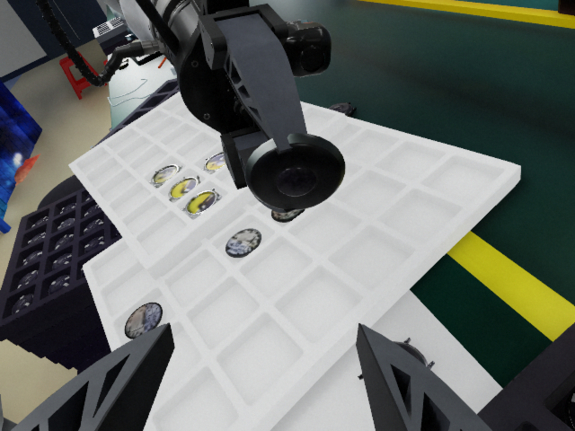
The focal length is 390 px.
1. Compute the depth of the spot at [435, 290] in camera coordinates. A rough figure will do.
about 38 centimetres
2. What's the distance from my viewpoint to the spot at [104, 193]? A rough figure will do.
about 72 centimetres
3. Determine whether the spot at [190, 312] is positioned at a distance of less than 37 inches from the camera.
yes
